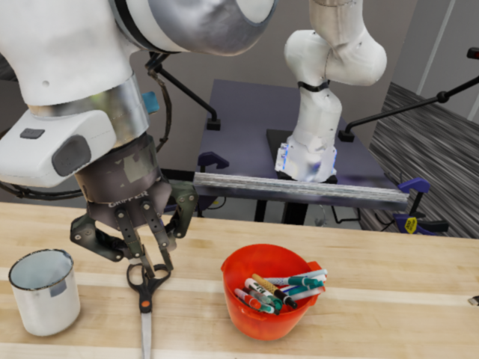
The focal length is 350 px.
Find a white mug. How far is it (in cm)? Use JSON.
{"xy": [43, 296], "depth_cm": 43.2}
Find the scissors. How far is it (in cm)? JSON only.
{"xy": [145, 297], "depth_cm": 53.3}
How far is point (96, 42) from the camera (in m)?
0.253
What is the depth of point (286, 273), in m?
0.575
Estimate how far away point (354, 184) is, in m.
1.060
